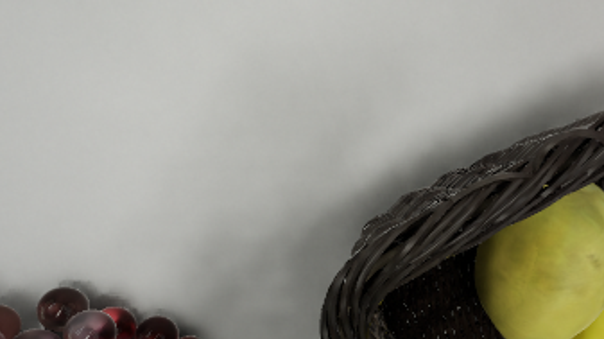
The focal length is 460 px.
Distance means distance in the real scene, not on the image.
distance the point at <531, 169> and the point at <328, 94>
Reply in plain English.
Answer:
The Euclidean distance from the point at <531, 169> to the point at <328, 94> measures 103 mm.
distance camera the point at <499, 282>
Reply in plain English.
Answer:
Measured from the camera, the point at <499, 282> is 182 mm away.
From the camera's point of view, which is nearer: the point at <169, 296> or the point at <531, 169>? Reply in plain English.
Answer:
Out of the point at <169, 296> and the point at <531, 169>, closest to the camera is the point at <531, 169>.
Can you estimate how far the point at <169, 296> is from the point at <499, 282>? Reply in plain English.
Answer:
The distance separating the point at <499, 282> and the point at <169, 296> is roughly 153 mm.
